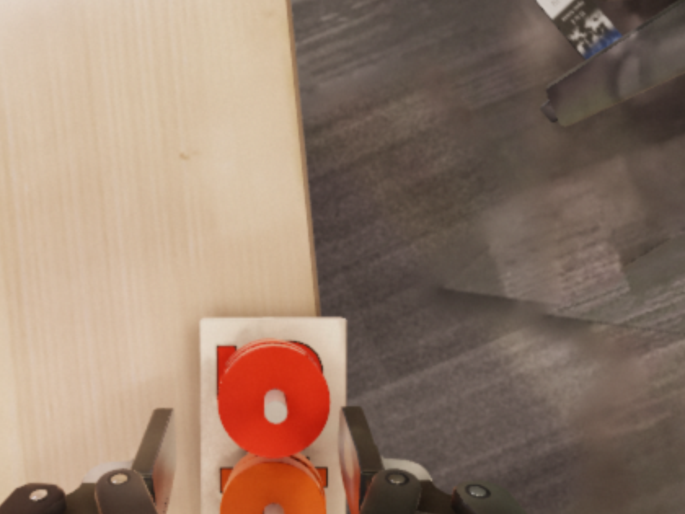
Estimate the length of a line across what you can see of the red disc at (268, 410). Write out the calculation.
Actual span ~ 3.7 cm
Endpoints: (248, 451), (299, 350)
Apparent span = sqrt((299 - 248)**2 + (451 - 350)**2) = 113 px
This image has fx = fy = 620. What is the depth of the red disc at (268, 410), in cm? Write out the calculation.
Depth = focal length * actual span / apparent span = 620 * 3.7 / 113 = 20.3 cm
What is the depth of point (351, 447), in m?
0.18
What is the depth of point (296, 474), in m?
0.21
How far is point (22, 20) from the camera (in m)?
0.24
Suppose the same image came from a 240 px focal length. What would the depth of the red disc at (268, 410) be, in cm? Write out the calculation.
Depth = focal length * actual span / apparent span = 240 * 3.7 / 113 = 7.9 cm
